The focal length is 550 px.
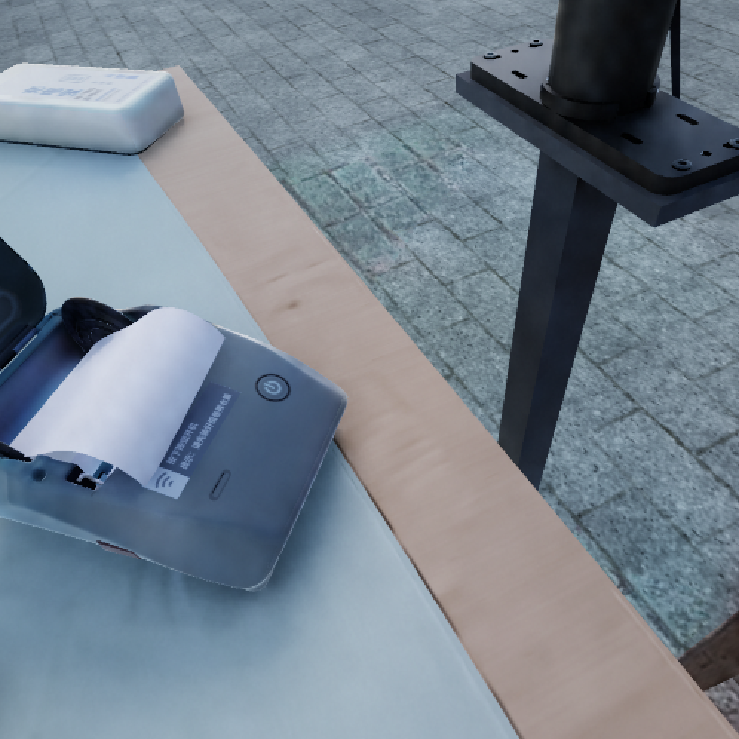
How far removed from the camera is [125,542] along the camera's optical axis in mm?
156

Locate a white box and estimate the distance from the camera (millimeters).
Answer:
[107,95], 404 millimeters

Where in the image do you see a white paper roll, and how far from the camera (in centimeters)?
[137,373], 16.9 centimeters

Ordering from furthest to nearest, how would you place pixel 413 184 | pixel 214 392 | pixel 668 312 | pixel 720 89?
1. pixel 720 89
2. pixel 413 184
3. pixel 668 312
4. pixel 214 392

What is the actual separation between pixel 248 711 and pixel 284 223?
254 millimetres

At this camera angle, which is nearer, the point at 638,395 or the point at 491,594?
the point at 491,594

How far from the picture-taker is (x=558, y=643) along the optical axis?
0.504 feet

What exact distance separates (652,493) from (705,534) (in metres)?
0.083

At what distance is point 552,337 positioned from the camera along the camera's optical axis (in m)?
0.477

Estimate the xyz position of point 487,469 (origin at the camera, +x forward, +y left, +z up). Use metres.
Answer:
(0.199, -0.044, -0.038)

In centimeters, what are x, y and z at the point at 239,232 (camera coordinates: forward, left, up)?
(32.6, 7.3, 7.5)

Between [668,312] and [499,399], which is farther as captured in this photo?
[668,312]

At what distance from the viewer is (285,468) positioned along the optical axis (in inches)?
6.75

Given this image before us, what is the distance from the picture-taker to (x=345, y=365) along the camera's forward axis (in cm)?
24.4

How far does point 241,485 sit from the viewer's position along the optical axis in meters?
0.164

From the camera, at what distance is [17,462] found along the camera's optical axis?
0.161m

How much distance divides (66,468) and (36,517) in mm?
19

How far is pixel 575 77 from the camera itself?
33.8 cm

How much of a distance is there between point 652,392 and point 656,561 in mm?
296
